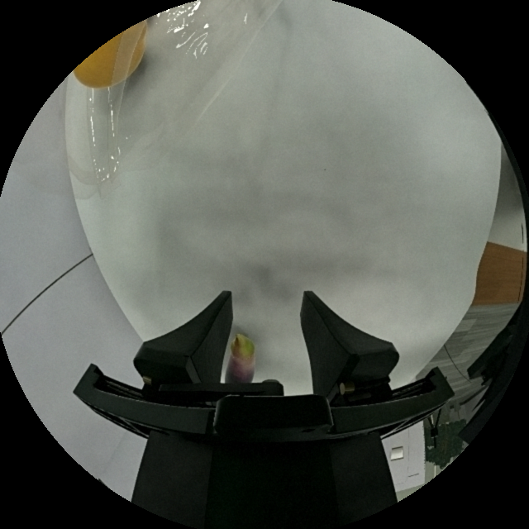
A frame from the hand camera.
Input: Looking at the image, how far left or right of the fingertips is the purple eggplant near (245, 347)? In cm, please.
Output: Roughly 2.3 centimetres left for the purple eggplant near (245, 347).
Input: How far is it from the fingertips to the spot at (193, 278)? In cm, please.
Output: It's 11.4 centimetres.
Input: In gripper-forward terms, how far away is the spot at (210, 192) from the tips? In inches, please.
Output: 2.2 inches.
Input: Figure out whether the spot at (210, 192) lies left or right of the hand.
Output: Should be left.
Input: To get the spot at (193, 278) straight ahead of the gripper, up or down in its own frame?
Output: In the gripper's own frame, the vertical direction toward the spot at (193, 278) is down.
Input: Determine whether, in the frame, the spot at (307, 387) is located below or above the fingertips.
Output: In the frame, the spot at (307, 387) is below the fingertips.
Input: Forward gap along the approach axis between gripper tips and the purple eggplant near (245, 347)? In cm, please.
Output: Still 4.0 centimetres.
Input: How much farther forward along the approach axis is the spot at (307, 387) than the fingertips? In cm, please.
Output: The spot at (307, 387) is 6.5 centimetres ahead.
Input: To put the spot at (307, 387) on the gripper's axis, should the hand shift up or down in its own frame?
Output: To aim directly at the spot at (307, 387), the end effector must shift, in its own frame, down.
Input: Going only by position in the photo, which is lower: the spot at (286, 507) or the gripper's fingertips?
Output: The spot at (286, 507) is lower in the photo.
